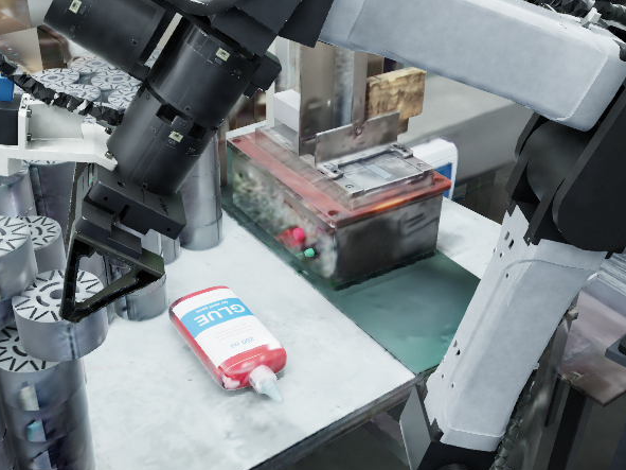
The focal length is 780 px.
Does the gap between the lens and the rotor core at (3, 242) exceed 1400 millimeters? (Y/N) Answer: N.
Distance of the red glue bottle at (199, 315) from the lens? I need it in millimetres. Just the number. Answer: 935
Please tell me the depth of the wooden block at (387, 92) as seen from the camera. I need it in millimetres. Just the number. Answer: 1060
Camera distance of the point at (292, 414)? I need it in millimetres. Just the number. Answer: 863
Tell me how far into the scene the point at (410, 244) sits, measured from the camera. I need it in millimetres. Just the number. Answer: 1100
